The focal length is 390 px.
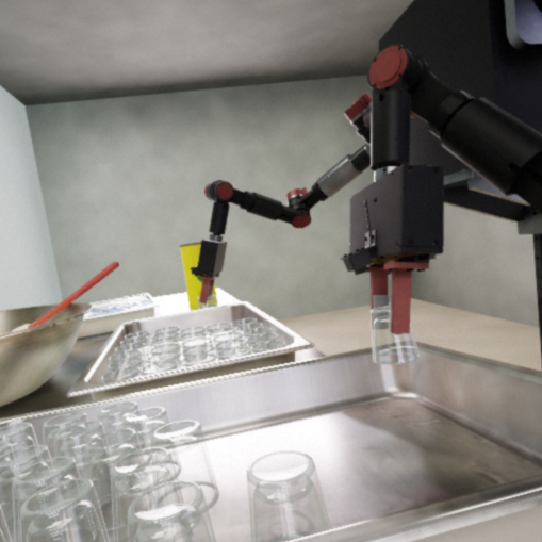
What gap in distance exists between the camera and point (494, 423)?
1.167ft

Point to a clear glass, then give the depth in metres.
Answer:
(389, 354), 0.432 metres

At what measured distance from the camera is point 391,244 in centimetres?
40.8

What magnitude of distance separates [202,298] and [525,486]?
921mm

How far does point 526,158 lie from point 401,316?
0.189 metres

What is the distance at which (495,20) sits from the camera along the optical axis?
1.741 feet

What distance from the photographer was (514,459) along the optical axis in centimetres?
30.9

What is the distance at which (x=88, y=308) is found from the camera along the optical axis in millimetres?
763

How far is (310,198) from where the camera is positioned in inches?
47.14

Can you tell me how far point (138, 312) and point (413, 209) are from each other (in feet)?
3.360

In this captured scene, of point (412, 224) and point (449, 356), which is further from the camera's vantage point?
point (449, 356)

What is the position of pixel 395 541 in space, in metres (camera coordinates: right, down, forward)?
(0.050, 0.110, 0.157)

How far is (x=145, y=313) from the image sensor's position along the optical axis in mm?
1233

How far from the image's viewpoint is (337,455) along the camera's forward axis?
355mm

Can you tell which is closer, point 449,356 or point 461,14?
point 449,356

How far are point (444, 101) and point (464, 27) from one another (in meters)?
0.229

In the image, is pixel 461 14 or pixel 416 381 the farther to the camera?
pixel 461 14

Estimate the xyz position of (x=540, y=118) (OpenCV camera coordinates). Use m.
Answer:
(0.365, -0.206, 0.551)
